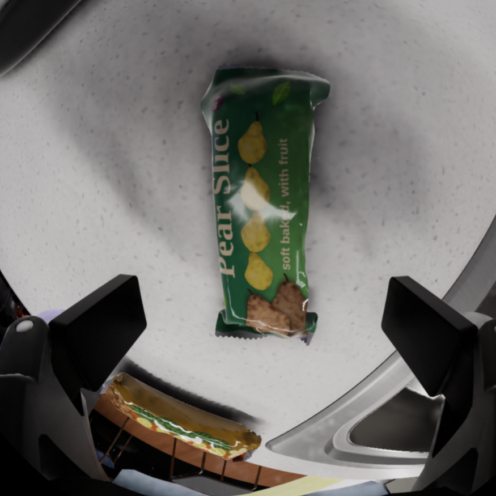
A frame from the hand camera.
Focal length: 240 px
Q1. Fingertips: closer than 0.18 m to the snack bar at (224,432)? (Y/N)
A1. Y

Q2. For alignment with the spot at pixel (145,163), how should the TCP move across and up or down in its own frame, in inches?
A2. To center the spot at pixel (145,163) on the tool axis, the gripper moves 2.3 in left and 2.0 in up.

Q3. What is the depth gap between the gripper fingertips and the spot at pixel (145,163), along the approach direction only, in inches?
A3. Looks like 1.1 in.

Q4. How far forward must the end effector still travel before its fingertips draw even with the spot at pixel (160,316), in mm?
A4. About 27 mm along the axis.

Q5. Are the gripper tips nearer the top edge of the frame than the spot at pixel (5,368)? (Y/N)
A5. Y.

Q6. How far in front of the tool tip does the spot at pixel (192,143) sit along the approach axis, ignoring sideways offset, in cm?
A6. I'd say 2.7 cm.

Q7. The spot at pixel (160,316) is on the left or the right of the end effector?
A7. The spot at pixel (160,316)? left.

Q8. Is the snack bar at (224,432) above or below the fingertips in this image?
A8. The snack bar at (224,432) appears below the fingertips in the image.

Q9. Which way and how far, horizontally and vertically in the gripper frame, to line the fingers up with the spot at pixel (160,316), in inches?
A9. The gripper should go 2.3 in left and 1.3 in down.

